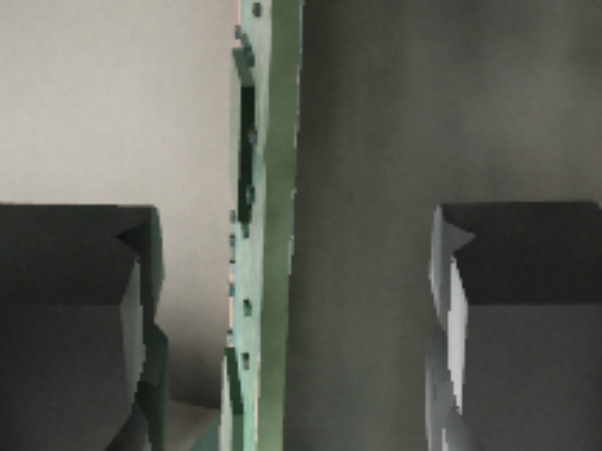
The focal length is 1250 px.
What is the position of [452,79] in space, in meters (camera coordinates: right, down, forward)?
(0.011, -0.011, 0.094)

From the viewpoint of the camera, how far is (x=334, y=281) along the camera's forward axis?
4.05 inches

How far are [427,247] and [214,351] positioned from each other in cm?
2.2

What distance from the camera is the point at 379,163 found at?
0.098m

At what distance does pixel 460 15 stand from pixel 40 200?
41 millimetres

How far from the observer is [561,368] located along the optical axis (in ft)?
0.209

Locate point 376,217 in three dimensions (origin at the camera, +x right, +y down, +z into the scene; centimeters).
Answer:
(0.6, -0.1, 10.0)

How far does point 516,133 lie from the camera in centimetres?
9.4

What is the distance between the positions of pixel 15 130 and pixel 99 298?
0.048 metres

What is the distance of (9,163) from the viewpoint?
4.29 inches

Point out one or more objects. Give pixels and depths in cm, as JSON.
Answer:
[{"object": "green ram stick", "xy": [270, 77], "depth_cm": 6.9}]

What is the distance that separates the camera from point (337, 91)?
0.097m

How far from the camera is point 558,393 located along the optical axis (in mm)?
64

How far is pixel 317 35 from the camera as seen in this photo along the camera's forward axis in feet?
0.317
